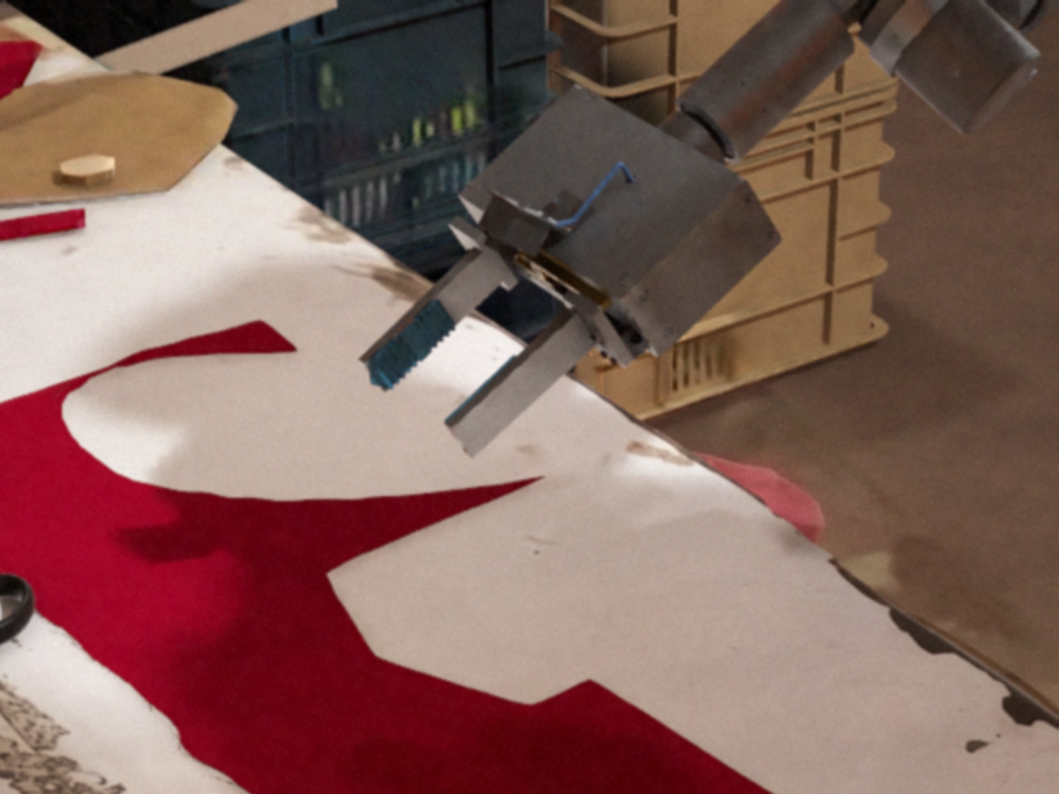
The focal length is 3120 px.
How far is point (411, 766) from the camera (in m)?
1.43
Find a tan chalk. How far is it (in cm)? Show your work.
Position in the image: (95, 164)
Endpoints: (60, 169), (114, 169)
Span in pixels = 114 - 60 = 54 px
True span ≈ 3.4 cm
Depth = focal length · true span / span in pixels = 3120 · 3.4 / 54 = 196.4 cm
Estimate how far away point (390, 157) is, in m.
3.06
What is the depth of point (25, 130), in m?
2.05
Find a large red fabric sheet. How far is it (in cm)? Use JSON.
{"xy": [251, 608], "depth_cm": 154.9}
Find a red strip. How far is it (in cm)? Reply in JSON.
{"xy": [12, 231], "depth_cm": 192.7}
